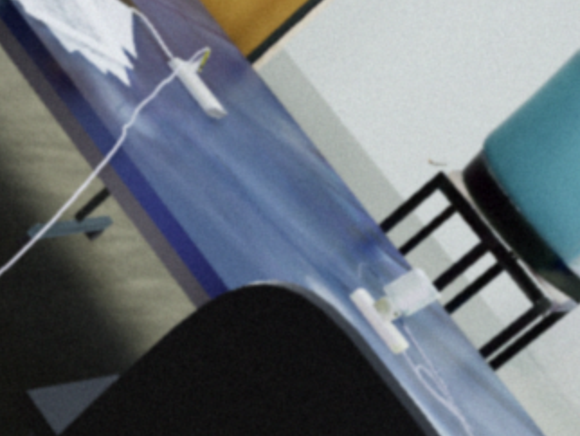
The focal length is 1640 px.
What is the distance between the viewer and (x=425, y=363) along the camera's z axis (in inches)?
131.98

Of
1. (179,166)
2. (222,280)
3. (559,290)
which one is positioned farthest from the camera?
(559,290)

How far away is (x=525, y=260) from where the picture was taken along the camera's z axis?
3714 mm

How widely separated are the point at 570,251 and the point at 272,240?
0.869 metres

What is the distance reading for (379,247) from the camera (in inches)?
146.01

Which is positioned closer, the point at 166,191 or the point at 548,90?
the point at 166,191

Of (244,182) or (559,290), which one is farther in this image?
(559,290)

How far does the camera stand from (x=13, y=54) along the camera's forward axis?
2.908 meters

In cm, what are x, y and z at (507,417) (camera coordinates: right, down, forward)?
(46.3, 42.7, 356.5)

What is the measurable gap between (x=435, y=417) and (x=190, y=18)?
1176mm

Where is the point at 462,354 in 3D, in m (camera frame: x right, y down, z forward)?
(0.375, 0.298, 3.635)

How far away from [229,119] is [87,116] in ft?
2.272

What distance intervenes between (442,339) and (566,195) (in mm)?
418

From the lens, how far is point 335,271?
3.296m

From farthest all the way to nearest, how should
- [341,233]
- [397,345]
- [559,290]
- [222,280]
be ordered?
[559,290] → [341,233] → [397,345] → [222,280]

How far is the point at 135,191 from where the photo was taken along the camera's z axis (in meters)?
2.767

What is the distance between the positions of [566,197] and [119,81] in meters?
1.125

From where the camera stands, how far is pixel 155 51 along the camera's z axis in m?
3.368

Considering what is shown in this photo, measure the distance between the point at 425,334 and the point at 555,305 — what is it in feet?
1.360

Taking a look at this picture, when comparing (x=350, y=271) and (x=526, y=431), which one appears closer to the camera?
(x=350, y=271)

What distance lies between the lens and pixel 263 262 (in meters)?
2.962

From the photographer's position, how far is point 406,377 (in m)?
3.170

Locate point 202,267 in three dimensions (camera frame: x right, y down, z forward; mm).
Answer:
(-145, 82, 2725)
